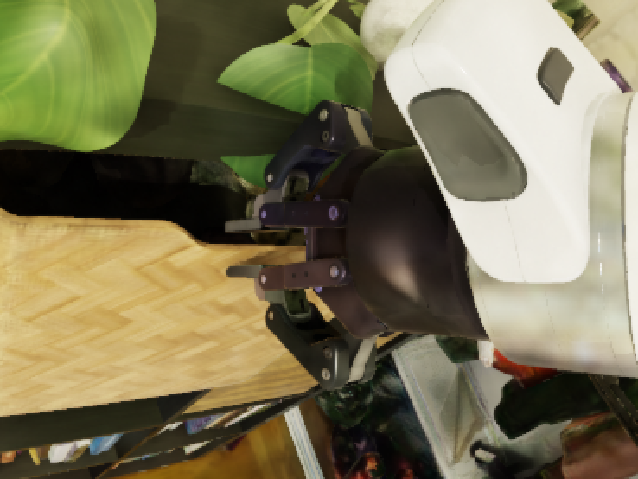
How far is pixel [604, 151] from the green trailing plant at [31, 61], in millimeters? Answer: 151 mm
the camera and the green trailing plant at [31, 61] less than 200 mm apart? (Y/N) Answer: Y
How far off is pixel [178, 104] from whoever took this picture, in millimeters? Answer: 217 mm
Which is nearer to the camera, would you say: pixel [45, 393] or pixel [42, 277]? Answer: pixel [42, 277]
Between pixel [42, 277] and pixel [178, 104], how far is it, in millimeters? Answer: 110 mm
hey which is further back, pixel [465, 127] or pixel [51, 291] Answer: pixel [51, 291]
